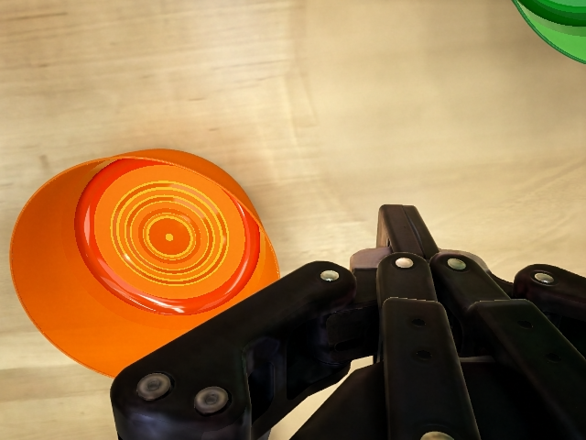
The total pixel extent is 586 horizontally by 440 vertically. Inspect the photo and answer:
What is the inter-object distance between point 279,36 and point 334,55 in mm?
26

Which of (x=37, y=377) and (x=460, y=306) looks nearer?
(x=460, y=306)

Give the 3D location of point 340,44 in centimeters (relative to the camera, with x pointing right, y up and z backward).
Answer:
(2.1, 7.9, -22.9)

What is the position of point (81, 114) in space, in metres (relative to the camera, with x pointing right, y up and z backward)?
(-0.101, 0.051, -0.244)

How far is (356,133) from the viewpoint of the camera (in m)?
0.247

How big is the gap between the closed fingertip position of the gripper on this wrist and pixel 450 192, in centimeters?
10.6

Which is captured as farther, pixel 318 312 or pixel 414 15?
pixel 414 15

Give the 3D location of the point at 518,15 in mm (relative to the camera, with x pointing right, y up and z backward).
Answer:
(99, 89, -223)

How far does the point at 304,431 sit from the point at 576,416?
0.128ft

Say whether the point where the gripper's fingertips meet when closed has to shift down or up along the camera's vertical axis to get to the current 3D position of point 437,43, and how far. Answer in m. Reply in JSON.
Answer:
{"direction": "up", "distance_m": 0.082}

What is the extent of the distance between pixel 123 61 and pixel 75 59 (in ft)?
0.071

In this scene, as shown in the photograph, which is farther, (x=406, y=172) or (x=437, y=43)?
(x=406, y=172)

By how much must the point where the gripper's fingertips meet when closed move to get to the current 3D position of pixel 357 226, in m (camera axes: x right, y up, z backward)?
(0.001, 0.000, -0.102)

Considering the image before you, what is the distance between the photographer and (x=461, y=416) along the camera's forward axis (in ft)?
0.235

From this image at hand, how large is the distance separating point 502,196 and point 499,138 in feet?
0.102

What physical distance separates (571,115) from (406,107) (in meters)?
0.079

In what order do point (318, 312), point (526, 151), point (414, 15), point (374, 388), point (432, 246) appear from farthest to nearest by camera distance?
point (526, 151) > point (414, 15) > point (432, 246) > point (318, 312) > point (374, 388)

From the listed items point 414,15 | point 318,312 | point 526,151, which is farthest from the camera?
point 526,151

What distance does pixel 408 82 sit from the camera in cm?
23.6

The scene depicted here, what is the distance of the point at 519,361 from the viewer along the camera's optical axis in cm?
8.4

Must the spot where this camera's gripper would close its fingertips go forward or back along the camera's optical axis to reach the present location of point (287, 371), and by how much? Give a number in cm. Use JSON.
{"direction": "back", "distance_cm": 4.7}

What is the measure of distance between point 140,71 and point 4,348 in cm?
19.2

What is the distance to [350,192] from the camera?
0.260 metres

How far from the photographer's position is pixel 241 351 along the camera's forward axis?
92 mm

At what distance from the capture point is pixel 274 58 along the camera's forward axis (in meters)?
0.232

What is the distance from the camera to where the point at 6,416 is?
331 mm

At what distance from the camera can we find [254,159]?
0.831 ft
